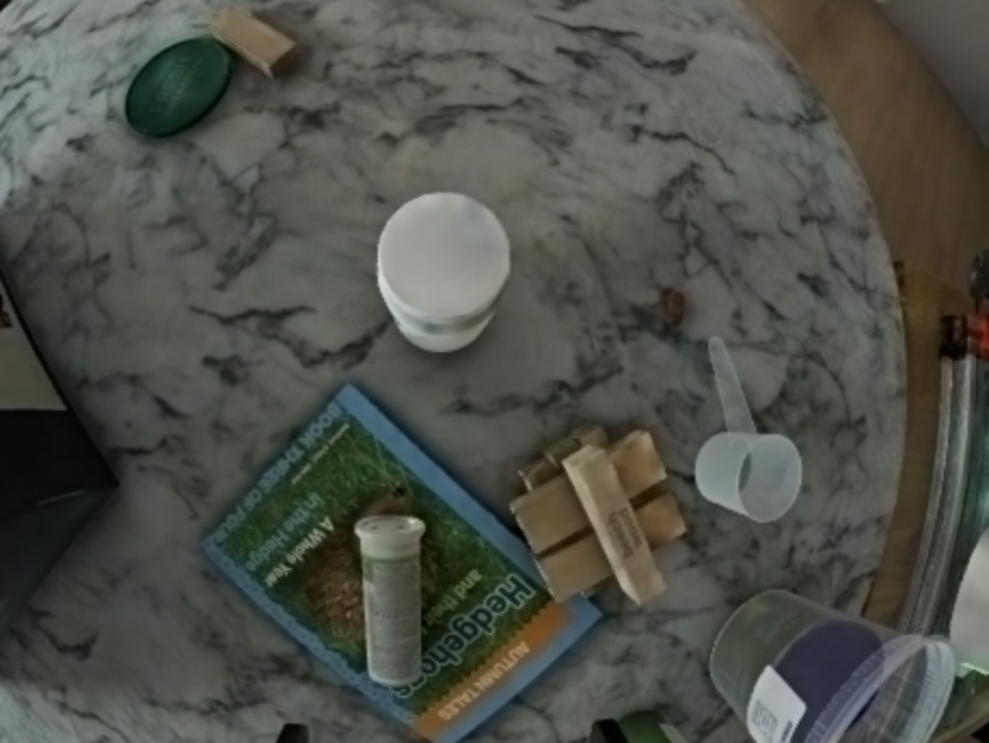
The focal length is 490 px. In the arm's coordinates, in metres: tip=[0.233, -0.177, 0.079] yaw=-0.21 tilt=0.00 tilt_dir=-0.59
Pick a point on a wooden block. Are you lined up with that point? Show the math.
Wooden block: pixel (597, 500)
Spot straight below the gripper: (443, 595)
Error right in the image: about 0.062 m
Error up in the image: about 0.064 m
Image right, in the arm's axes = (cos(yaw), sin(yaw)) = (cos(-0.21), sin(-0.21)) = (0.978, -0.208)
Image up, in the arm's axes = (-sin(yaw), cos(yaw)) = (0.208, 0.978)
Move = error right * image right + error up * image up = 0.062 * (0.978, -0.208) + 0.064 * (0.208, 0.978) = (0.074, 0.050) m
New position = tip + move = (0.233, -0.177) + (0.074, 0.050) = (0.307, -0.127) m
Distance to move = sqrt(0.074^2 + 0.050^2) = 0.089 m
Lined up (within 0.02 m)? 0.089 >= 0.02, so no
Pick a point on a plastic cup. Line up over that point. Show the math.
Plastic cup: pixel (774, 672)
Spot straight below the gripper: (443, 595)
Error right in the image: about 0.177 m
Error up in the image: about -0.042 m
Image right, in the arm's axes = (cos(yaw), sin(yaw)) = (cos(-0.21), sin(-0.21)) = (0.978, -0.208)
Image up, in the arm's axes = (-sin(yaw), cos(yaw)) = (0.208, 0.978)
Move = error right * image right + error up * image up = 0.177 * (0.978, -0.208) + (-0.042) * (0.208, 0.978) = (0.164, -0.078) m
New position = tip + move = (0.233, -0.177) + (0.164, -0.078) = (0.397, -0.255) m
Distance to move = sqrt(0.164^2 + (-0.078)^2) = 0.182 m
Lined up before moving (within 0.02 m)? 0.182 >= 0.02, so no
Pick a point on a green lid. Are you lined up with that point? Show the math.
Green lid: pixel (158, 106)
Spot straight below the gripper: (443, 595)
Error right in the image: about -0.194 m
Error up in the image: about 0.304 m
Image right, in the arm's axes = (cos(yaw), sin(yaw)) = (cos(-0.21), sin(-0.21)) = (0.978, -0.208)
Image up, in the arm's axes = (-sin(yaw), cos(yaw)) = (0.208, 0.978)
Move = error right * image right + error up * image up = -0.194 * (0.978, -0.208) + 0.304 * (0.208, 0.978) = (-0.127, 0.338) m
New position = tip + move = (0.233, -0.177) + (-0.127, 0.338) = (0.106, 0.161) m
Distance to move = sqrt((-0.127)^2 + 0.338^2) = 0.361 m
Lined up (within 0.02 m)? 0.361 >= 0.02, so no
